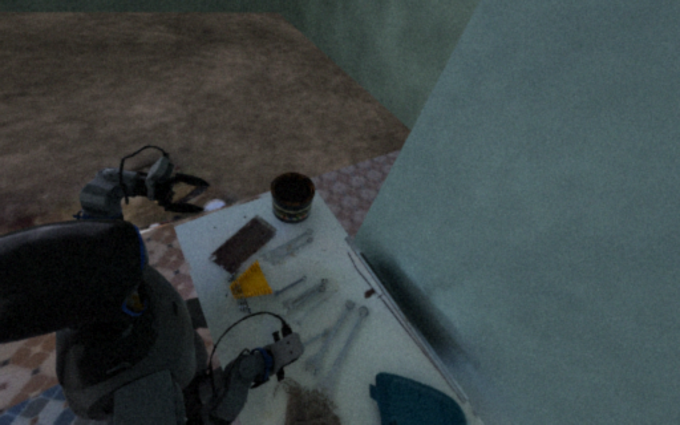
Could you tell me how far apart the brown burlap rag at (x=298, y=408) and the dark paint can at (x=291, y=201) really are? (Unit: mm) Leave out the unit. 565
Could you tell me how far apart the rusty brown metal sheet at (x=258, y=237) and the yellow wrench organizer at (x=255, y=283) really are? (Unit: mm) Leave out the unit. 161
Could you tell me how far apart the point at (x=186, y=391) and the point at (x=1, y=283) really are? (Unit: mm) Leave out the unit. 593
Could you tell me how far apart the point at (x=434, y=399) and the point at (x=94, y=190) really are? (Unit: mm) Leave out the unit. 884
